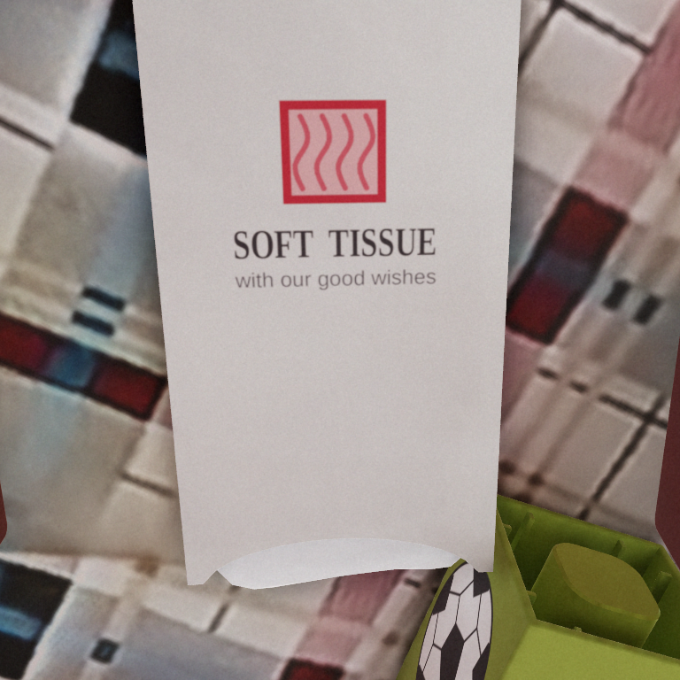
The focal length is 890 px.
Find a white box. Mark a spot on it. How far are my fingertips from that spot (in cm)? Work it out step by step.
Where the fingertips would meet: pixel (334, 409), depth: about 7.5 cm
White box: pixel (387, 351), depth: about 10.8 cm
Forward = object depth - fingertip depth = 10.8 - 7.5 = 3.3 cm
Right of the fingertips: about 0.5 cm
Down from the fingertips: about -0.4 cm
Total distance = sqrt(forward^2 + right^2 + down^2) = sqrt(3.3^2 + 0.5^2 + (-0.4)^2) = 3.4 cm
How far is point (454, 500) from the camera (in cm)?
11.6
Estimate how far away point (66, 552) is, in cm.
13.8
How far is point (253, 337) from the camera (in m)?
0.106
